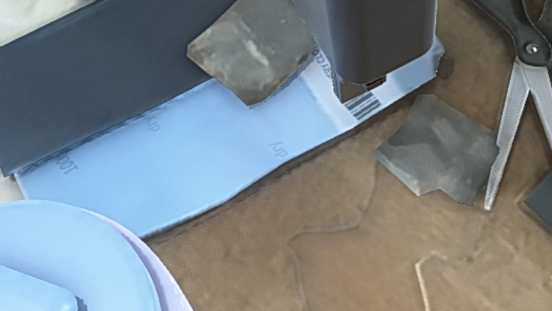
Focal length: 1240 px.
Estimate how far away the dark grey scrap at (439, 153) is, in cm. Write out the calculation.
Actual size ~ 5.2 cm
Edge pixels: (398, 128), (487, 183)
Size in the image = sqrt((487 - 398)**2 + (183 - 128)**2) = 105 px
Distance from the camera = focal length * actual size / size in the image = 1240 * 5.2 / 105 = 61.4 cm
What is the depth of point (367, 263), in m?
0.60
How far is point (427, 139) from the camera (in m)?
0.62
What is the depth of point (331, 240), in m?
0.60
